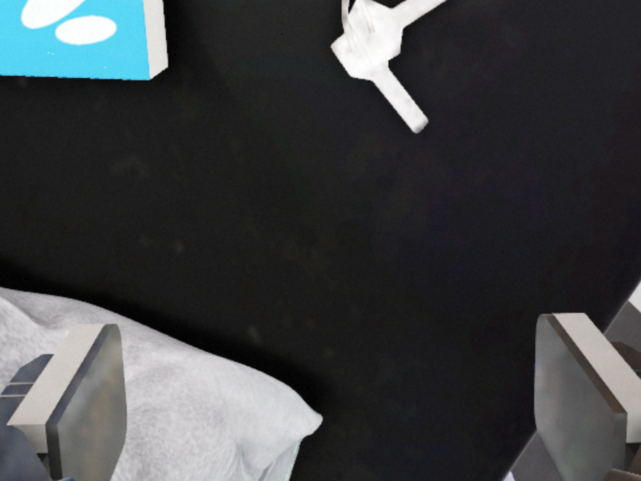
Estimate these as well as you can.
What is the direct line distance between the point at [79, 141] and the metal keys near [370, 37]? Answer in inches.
Estimated: 4.5 in.
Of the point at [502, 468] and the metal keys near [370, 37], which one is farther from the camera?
The point at [502, 468] is further away.
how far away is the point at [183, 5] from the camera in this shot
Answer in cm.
Depth: 31.4 cm.
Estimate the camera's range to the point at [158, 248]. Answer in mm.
340 mm, roughly.
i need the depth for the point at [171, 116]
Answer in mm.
Roughly 326 mm.
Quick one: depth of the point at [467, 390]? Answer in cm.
The depth is 36.0 cm.
